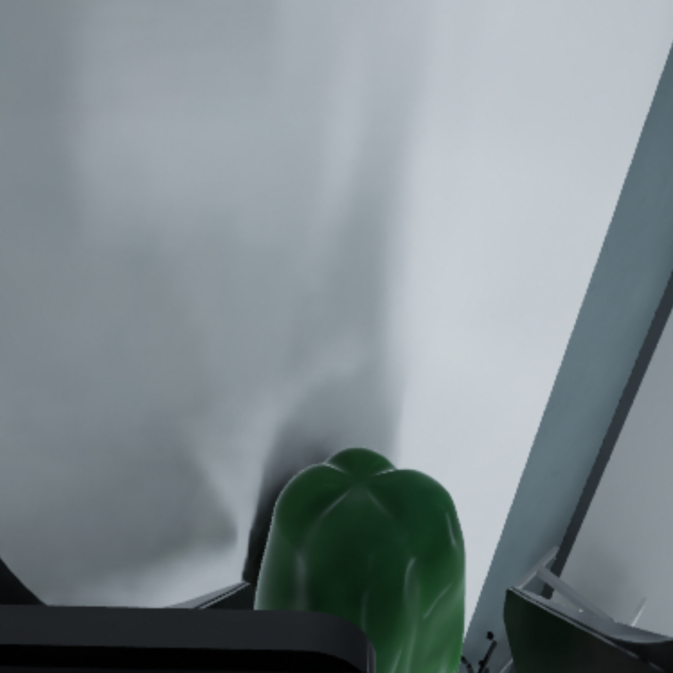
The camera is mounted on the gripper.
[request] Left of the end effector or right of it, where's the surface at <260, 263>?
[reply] left
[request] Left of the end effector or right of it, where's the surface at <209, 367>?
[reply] left
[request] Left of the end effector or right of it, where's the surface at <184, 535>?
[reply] left
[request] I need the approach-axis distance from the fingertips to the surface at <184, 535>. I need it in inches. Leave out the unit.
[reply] 0.2
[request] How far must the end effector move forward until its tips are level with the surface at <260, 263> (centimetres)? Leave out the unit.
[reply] 1.8
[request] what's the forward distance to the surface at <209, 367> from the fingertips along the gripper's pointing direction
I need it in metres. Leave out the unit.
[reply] 0.009
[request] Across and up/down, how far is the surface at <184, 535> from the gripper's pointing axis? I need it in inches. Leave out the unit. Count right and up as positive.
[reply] -2.2, 0.7
